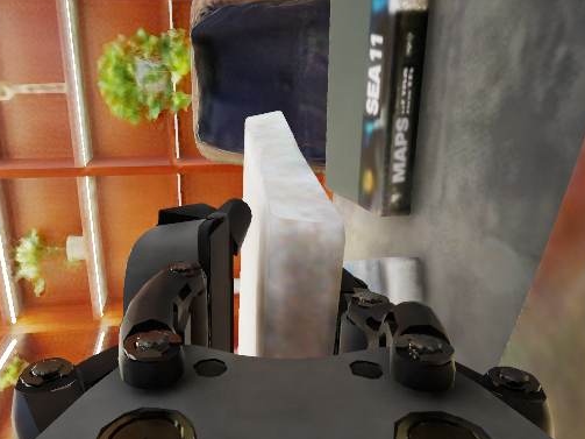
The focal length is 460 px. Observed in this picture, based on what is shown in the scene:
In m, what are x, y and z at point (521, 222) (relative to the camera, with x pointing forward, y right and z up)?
(0.265, 0.126, -0.002)

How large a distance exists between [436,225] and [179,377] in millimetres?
304

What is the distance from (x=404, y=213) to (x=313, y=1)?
64.4cm

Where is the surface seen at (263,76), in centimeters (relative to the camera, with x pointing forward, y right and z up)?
(92.6, -6.0, 28.5)

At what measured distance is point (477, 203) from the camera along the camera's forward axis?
0.988ft

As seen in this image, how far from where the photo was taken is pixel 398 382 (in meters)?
0.074

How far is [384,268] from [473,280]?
0.085m

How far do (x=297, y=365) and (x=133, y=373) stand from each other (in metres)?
0.027

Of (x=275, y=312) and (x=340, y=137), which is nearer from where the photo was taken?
(x=275, y=312)

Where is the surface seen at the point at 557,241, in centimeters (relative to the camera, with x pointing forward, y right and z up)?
(19.4, 10.6, -0.9)

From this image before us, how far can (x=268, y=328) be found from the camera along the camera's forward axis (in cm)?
12.2

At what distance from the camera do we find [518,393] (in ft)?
0.290

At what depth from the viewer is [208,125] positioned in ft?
3.327

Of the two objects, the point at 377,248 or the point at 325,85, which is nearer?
the point at 377,248

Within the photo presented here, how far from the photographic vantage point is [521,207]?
0.264 m

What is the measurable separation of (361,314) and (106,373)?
0.056 metres

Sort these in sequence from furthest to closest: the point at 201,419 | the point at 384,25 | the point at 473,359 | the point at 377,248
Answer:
1. the point at 377,248
2. the point at 384,25
3. the point at 473,359
4. the point at 201,419

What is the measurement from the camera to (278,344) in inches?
4.79

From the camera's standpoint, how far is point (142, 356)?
2.60 inches

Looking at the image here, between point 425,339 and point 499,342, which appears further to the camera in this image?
point 499,342

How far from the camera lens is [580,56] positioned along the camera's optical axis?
225mm

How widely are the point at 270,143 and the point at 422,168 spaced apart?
0.207 meters

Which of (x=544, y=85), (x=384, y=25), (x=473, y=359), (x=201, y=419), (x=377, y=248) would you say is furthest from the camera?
(x=377, y=248)
